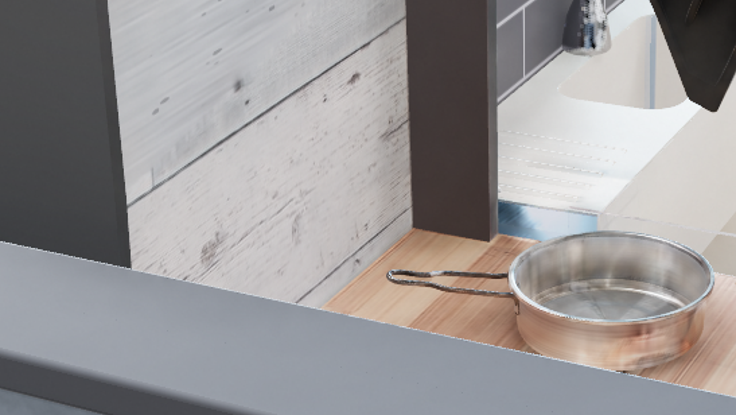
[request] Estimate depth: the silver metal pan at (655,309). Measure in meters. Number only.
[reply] 0.953
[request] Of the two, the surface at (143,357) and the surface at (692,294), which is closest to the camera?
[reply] surface at (143,357)
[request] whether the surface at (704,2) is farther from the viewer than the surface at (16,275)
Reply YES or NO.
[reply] YES
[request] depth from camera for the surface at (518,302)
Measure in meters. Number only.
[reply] 0.921
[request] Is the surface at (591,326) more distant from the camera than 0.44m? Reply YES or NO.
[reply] YES
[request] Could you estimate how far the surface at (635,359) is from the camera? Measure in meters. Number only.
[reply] 0.895
